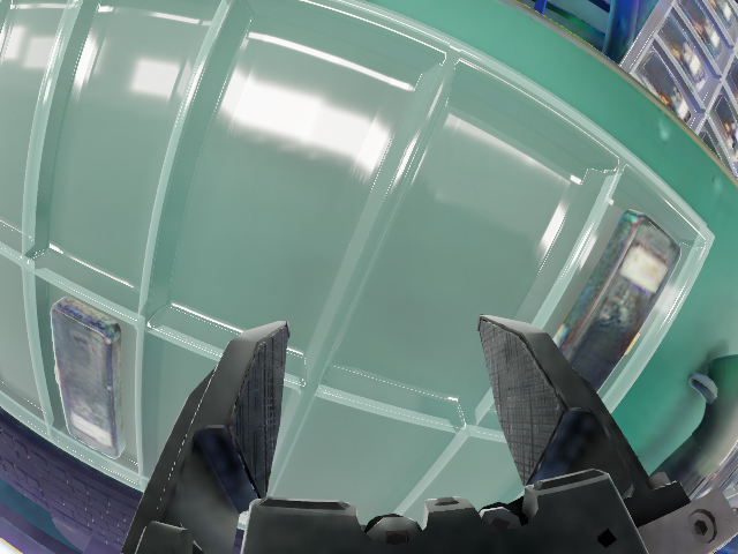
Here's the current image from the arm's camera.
Range to the surface at column 648, row 548?

25 mm

Is the surface at column 626, row 279 nearer the camera than the surface at column 510, row 375, or is it the reverse?

the surface at column 510, row 375

How much more distant than the surface at column 633, row 337 is the surface at column 579, row 27?

548 mm

How far is the surface at column 633, row 87 from me, looking through this camera?

128 mm

Compute the depth of the surface at column 103, row 552 in camera coordinates.

247 mm

